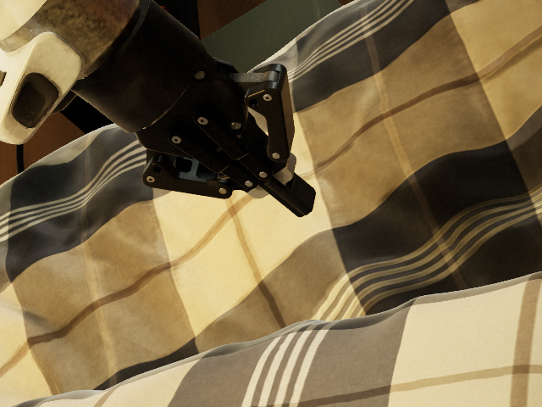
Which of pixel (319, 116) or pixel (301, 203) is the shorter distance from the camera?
pixel (301, 203)
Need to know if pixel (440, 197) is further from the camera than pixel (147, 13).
Yes.
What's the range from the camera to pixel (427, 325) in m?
1.05
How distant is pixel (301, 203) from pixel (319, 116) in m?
0.29
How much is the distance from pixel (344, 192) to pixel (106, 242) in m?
0.24
